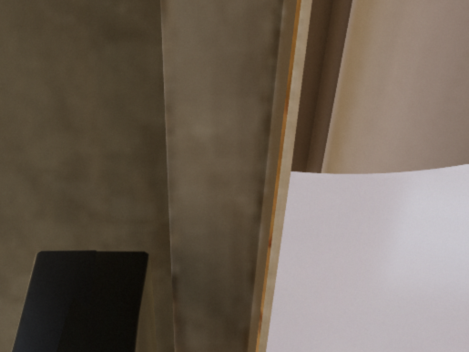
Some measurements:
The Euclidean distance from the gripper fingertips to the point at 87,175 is 24.3 cm.
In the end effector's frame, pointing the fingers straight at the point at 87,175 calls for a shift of 3.4 cm left and 9.8 cm down.
